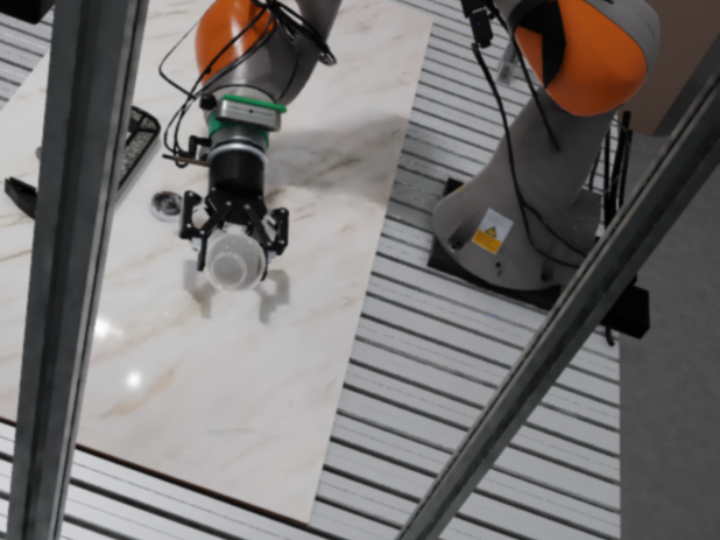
How wide does the hand have to open to take the clear glass jar near [237, 268]?

Approx. 7.6 centimeters.

What's the distance to the clear glass jar near [237, 268] from the camera position?

Approx. 118.6 centimeters.

